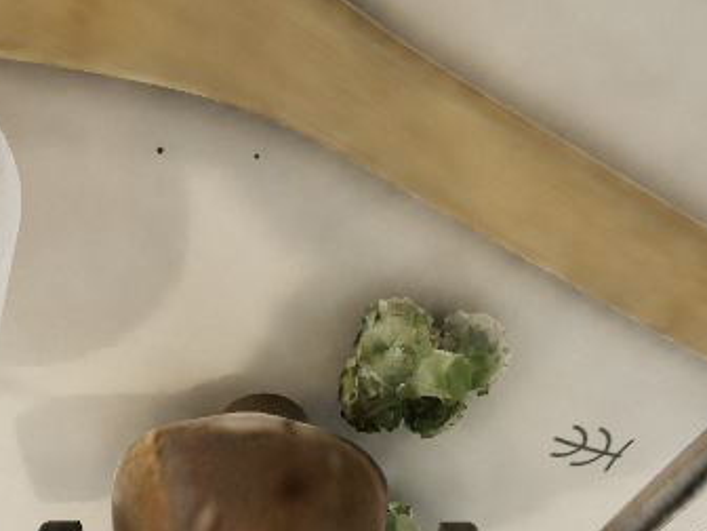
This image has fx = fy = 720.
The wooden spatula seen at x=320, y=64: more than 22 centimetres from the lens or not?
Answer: nope
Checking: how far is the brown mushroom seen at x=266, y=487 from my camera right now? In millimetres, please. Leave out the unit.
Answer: 132
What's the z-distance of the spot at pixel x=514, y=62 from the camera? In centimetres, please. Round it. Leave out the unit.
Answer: 14
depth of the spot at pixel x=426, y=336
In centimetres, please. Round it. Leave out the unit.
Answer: 15
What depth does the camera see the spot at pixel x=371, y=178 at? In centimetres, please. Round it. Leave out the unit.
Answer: 14
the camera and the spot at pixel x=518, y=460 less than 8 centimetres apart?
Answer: nope
